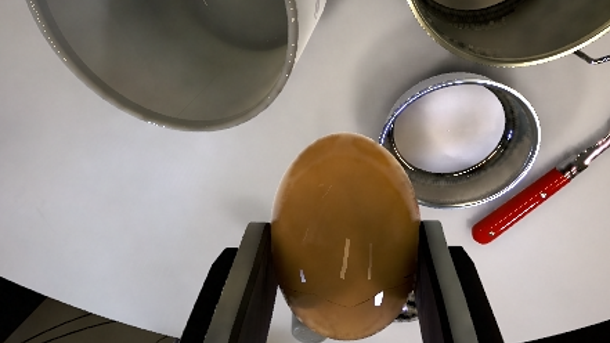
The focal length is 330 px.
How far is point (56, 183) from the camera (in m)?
0.269
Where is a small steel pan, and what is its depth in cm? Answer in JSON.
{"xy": [483, 133], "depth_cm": 22.7}
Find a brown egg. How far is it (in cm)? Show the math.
Pixel: (371, 208)
Edge pixels: (337, 303), (354, 133)
Apparent size = sqrt((354 - 337)^2 + (303 - 133)^2) = 171 px
Physical size: about 4.1 cm
Distance from the camera = focal length * physical size / apparent size = 330 * 4.1 / 171 = 7.9 cm
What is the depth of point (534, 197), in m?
0.240
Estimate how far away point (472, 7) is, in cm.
18.4
